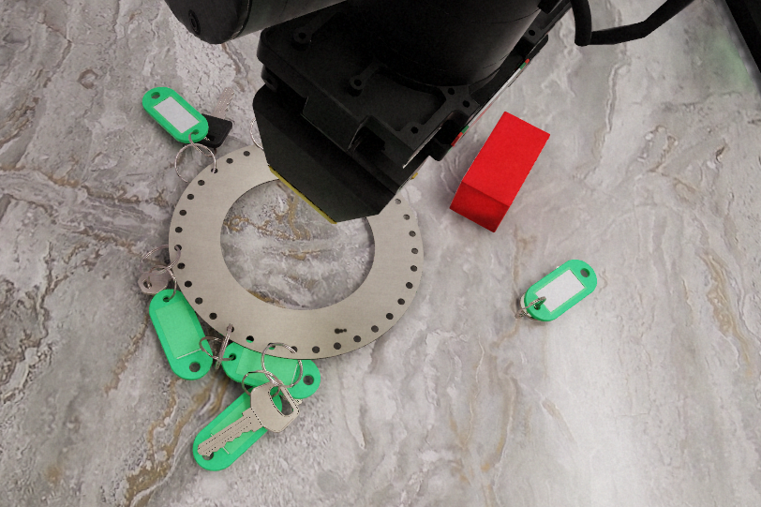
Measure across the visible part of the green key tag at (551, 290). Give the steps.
Real size ≈ 2.2 cm
Edges: (542, 278), (566, 310)
Apparent size = sqrt((566 - 542)^2 + (310 - 278)^2) = 40 px
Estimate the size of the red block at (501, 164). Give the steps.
Real size ≈ 6.6 cm
Edges: (470, 220), (526, 121)
Apparent size = sqrt((526 - 470)^2 + (220 - 121)^2) = 114 px
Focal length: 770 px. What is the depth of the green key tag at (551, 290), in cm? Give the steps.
Depth = focal length * real size / apparent size = 770 * 2.2 / 40 = 42.4 cm
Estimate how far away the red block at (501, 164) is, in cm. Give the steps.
Depth = focal length * real size / apparent size = 770 * 6.6 / 114 = 44.6 cm
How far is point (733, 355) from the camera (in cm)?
42.3
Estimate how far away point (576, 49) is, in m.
0.522
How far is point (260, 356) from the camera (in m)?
0.389
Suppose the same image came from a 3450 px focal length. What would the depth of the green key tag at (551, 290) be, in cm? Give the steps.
Depth = focal length * real size / apparent size = 3450 * 2.2 / 40 = 189.8 cm
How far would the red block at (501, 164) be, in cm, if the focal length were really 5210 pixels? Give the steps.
Depth = focal length * real size / apparent size = 5210 * 6.6 / 114 = 301.6 cm
